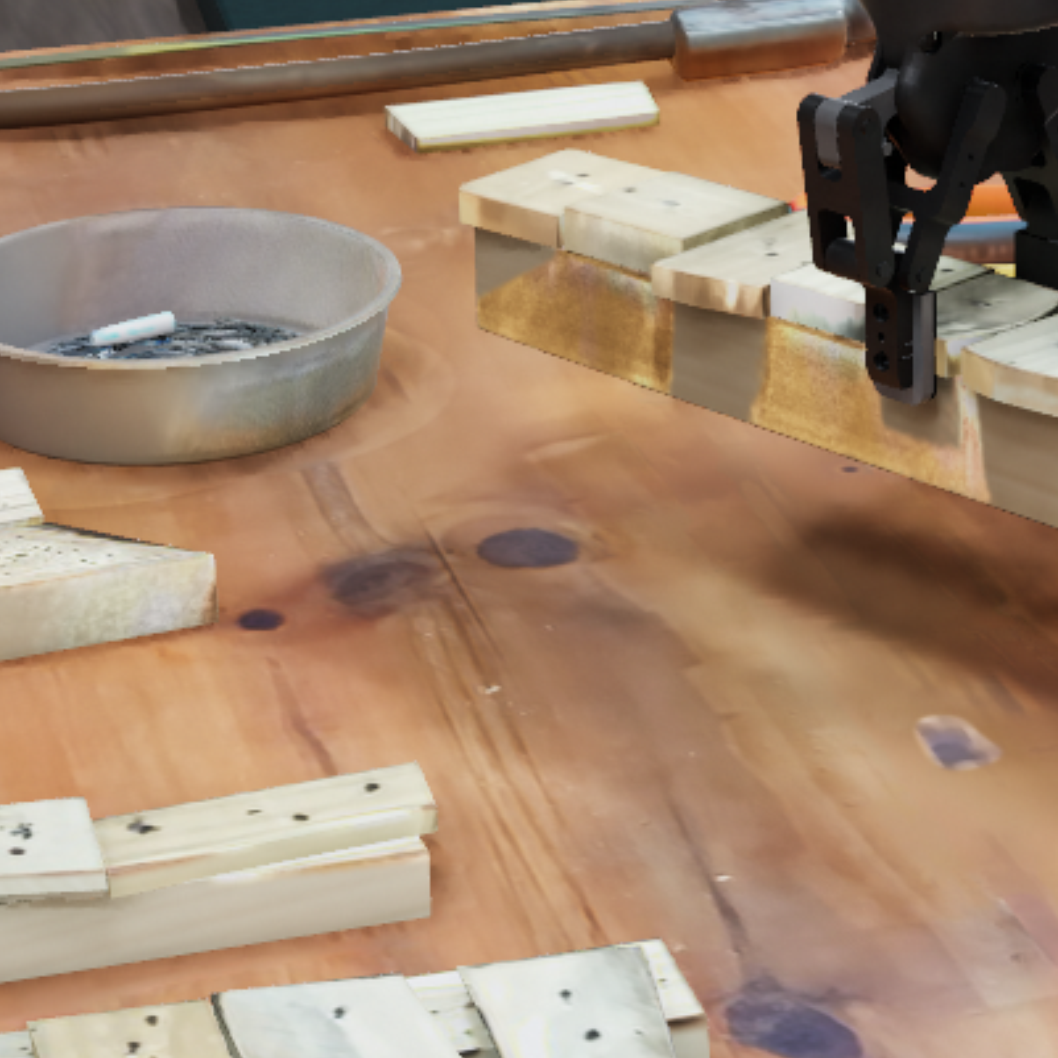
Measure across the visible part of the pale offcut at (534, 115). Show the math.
True span ≈ 12.0 cm
Edges: (391, 131), (656, 103)
Span in the image = √((656 - 391)² + (131 - 103)²) = 266 px
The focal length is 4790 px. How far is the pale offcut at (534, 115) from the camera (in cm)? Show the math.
Depth = focal length · true span / span in the image = 4790 · 12.0 / 266 = 216.1 cm
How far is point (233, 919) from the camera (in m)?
1.401
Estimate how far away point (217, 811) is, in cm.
141.5
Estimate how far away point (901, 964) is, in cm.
138.8
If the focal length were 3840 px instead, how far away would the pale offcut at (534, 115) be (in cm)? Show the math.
Depth = focal length · true span / span in the image = 3840 · 12.0 / 266 = 173.2 cm
